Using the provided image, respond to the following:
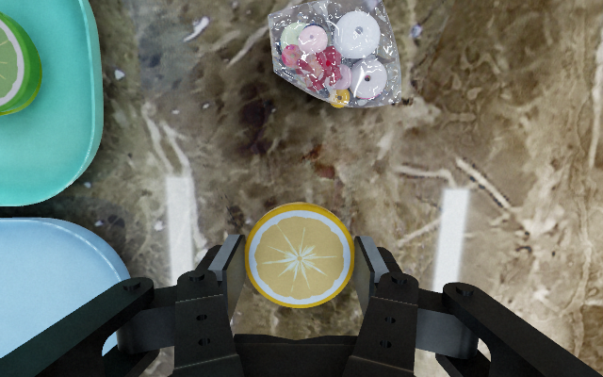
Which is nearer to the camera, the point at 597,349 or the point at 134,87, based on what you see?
the point at 134,87

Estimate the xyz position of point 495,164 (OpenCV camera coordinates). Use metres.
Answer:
(0.108, -0.013, 0.191)

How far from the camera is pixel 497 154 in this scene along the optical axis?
19.0 cm

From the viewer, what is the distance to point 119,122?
187 millimetres

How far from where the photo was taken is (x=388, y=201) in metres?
0.196

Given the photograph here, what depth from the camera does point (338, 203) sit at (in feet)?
0.646

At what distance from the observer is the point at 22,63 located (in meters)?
0.160

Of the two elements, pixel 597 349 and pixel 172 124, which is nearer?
pixel 172 124

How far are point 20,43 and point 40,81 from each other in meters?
0.023

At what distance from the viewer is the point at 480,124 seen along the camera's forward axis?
18.6 centimetres

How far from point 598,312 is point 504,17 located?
0.612ft

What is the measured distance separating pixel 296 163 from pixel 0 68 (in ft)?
0.487

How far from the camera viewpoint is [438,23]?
175mm

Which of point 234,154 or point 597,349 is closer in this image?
point 234,154

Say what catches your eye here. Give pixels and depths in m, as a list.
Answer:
- orange citrus slice (321, 250): 0.153 m

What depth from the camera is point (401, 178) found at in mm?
193

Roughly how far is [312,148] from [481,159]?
0.311 ft

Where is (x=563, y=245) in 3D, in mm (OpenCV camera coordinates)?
(155, 34, 202)
